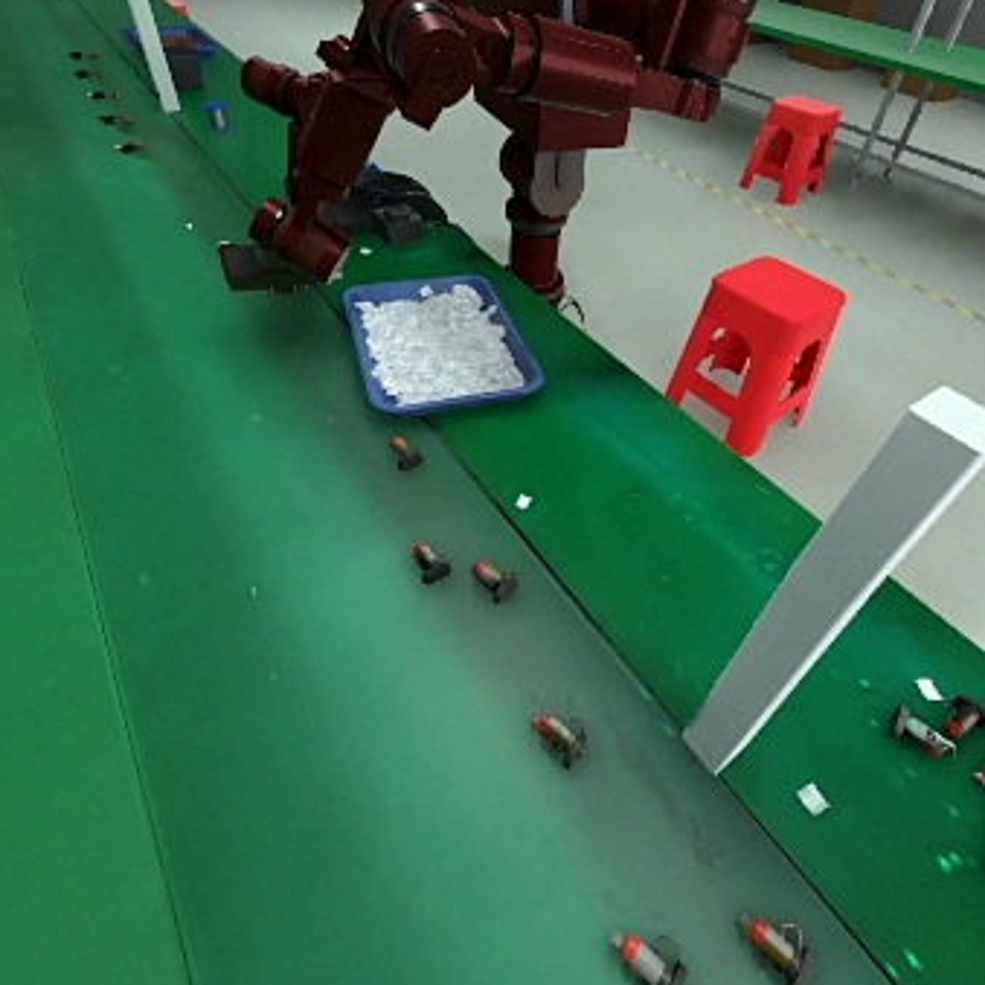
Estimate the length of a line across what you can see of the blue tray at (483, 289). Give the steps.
Actual span ≈ 25.2 cm
Opposite edges: (357, 355), (516, 329)
Span in pixels = √((516 - 357)² + (355 - 329)²) = 161 px
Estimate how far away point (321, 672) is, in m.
0.568
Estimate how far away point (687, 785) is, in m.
0.530
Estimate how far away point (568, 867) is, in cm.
47.6
